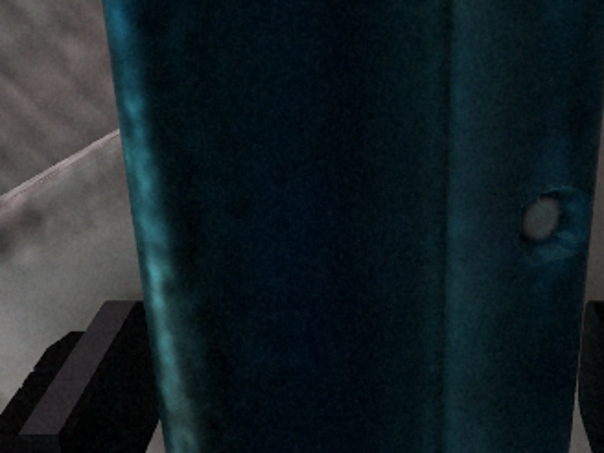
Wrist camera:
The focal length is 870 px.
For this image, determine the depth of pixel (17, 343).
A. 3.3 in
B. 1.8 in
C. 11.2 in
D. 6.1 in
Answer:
D. 6.1 in
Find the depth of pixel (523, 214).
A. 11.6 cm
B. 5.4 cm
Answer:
A. 11.6 cm
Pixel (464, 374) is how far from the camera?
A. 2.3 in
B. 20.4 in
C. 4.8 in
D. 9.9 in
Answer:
C. 4.8 in
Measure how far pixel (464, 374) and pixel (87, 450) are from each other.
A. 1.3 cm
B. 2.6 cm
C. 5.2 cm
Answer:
C. 5.2 cm
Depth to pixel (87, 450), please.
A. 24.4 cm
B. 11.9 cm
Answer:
B. 11.9 cm
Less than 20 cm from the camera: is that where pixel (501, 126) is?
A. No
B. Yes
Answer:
B. Yes
